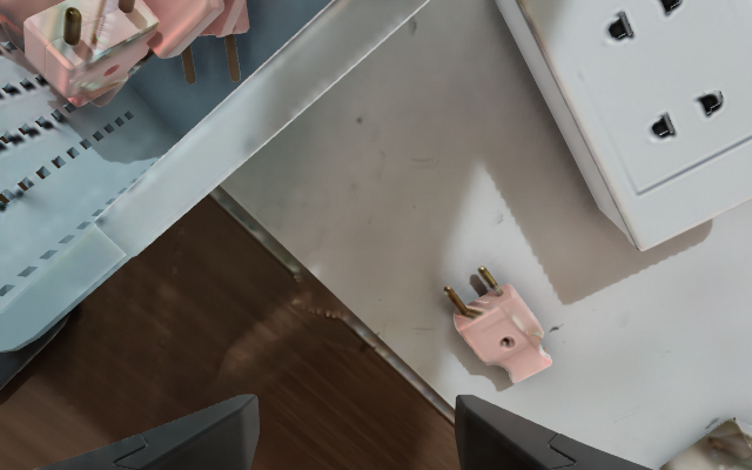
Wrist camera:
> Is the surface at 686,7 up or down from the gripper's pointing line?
up
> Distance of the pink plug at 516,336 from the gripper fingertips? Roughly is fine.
0.14 metres
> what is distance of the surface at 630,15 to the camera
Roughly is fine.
0.18 metres
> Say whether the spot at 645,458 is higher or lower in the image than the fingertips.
lower
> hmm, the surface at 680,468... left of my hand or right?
right
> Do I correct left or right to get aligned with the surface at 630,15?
right
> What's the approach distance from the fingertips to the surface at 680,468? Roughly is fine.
0.13 metres
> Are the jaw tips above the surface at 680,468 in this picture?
yes
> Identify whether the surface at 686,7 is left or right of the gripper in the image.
right
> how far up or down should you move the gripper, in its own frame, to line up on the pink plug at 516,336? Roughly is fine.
0.04 metres down
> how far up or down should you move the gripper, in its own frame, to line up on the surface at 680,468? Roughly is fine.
0.12 metres down
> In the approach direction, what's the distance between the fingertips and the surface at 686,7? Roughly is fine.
0.07 metres
